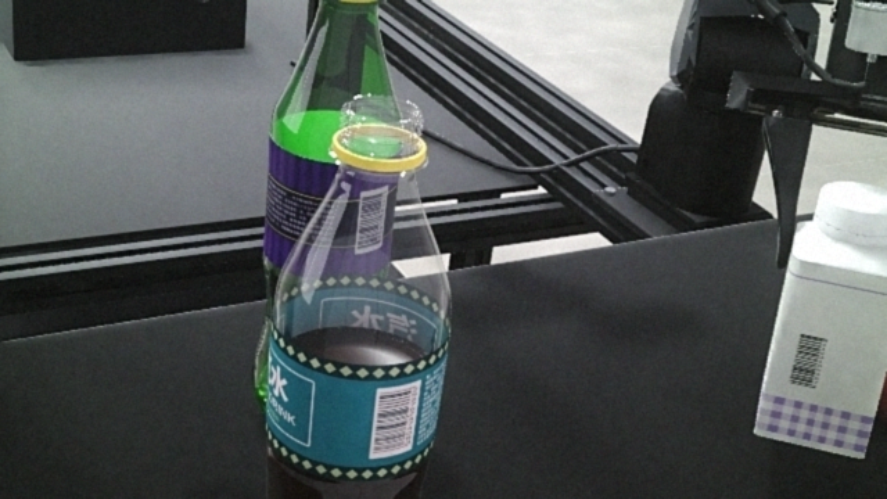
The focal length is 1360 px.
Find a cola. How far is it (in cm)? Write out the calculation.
Location: (366, 408)
Endpoints: (275, 293), (451, 303)
Span in pixels = √((451 − 275)² + (303 − 293)²) = 176 px
Real span ≈ 6.0 cm
Distance from the camera = focal length × real span ÷ span in pixels = 1360 × 6.0 ÷ 176 = 46.4 cm
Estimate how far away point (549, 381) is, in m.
0.76
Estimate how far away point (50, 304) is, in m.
0.96
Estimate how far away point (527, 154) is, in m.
1.20
